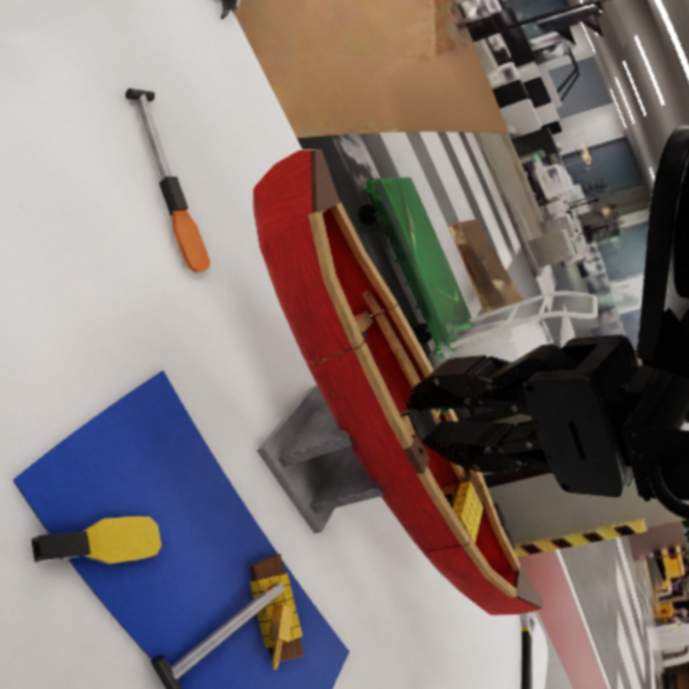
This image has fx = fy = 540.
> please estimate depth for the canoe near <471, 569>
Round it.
Looks like 39 centimeters.
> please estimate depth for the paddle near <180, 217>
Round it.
Looks like 40 centimeters.
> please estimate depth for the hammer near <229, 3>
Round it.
Looks like 56 centimeters.
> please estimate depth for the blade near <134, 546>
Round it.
Looks like 27 centimeters.
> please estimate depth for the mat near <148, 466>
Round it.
Looks like 31 centimeters.
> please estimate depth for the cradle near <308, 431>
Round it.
Looks like 42 centimeters.
